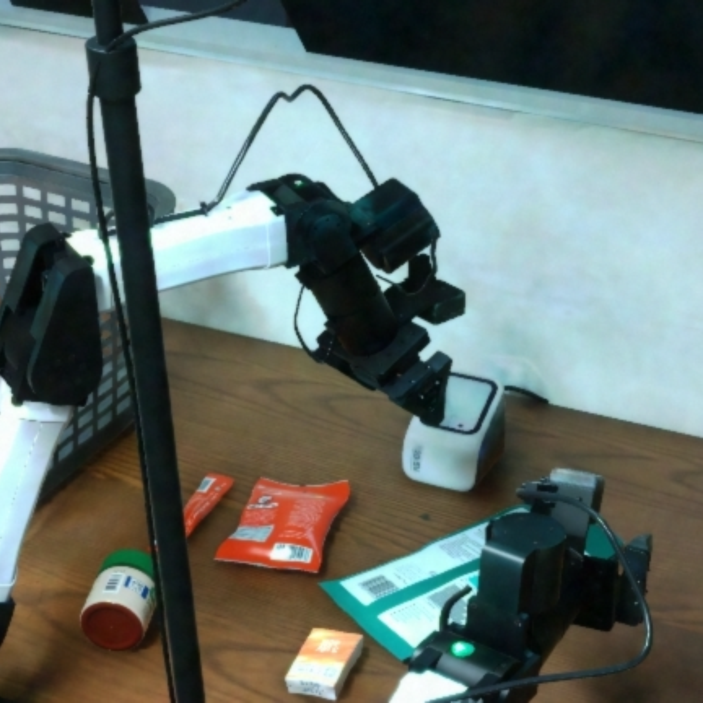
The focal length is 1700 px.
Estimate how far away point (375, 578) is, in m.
1.759
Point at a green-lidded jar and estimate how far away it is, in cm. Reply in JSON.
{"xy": [122, 604], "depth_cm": 163.5}
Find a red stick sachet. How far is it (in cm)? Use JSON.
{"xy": [207, 489], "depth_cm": 189.6}
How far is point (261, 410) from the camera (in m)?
2.058
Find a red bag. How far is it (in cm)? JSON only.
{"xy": [277, 536], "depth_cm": 179.5}
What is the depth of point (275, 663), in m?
1.658
